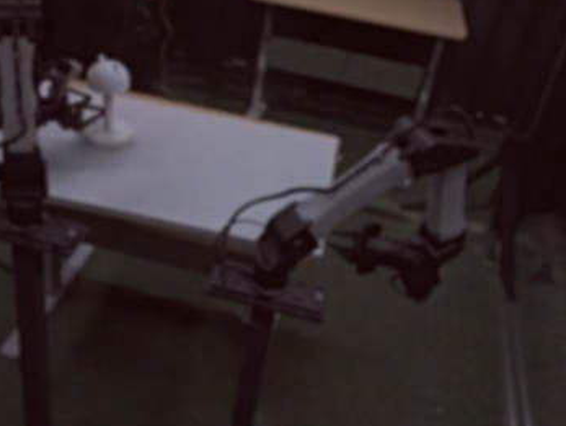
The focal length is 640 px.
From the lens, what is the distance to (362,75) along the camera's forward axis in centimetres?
282.5

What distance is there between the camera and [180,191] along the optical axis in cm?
136.2

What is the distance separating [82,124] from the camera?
4.472 ft

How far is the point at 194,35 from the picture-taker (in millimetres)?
3302

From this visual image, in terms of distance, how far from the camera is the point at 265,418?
1.658 metres

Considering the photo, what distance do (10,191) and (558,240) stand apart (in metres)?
2.111

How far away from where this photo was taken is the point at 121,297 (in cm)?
191.1

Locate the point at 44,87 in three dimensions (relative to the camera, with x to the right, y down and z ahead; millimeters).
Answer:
(-636, -337, 1661)

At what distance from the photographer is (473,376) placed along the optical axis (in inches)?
74.67

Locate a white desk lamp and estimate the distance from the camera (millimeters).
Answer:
(103,74), 1363 millimeters

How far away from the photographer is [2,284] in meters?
1.873

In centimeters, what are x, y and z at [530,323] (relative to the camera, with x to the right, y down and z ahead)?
(78.5, 34.6, 212.2)
